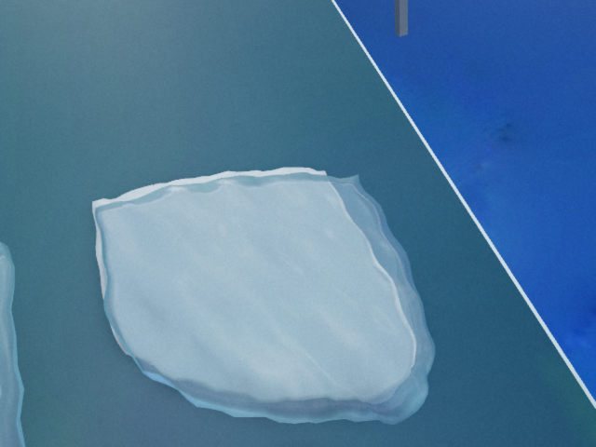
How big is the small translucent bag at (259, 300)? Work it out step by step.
True span ≈ 16.4 cm
Edges: (105, 311), (417, 290)
Span in pixels = √((417 − 105)² + (311 − 290)²) = 313 px
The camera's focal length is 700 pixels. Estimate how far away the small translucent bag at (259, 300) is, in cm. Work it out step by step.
Distance = focal length × true span / span in pixels = 700 × 16.4 / 313 = 36.7 cm
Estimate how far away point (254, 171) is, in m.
0.446
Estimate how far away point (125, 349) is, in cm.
35.5
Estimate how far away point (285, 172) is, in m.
0.444
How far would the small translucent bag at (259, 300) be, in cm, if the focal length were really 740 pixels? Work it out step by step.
Distance = focal length × true span / span in pixels = 740 × 16.4 / 313 = 38.8 cm
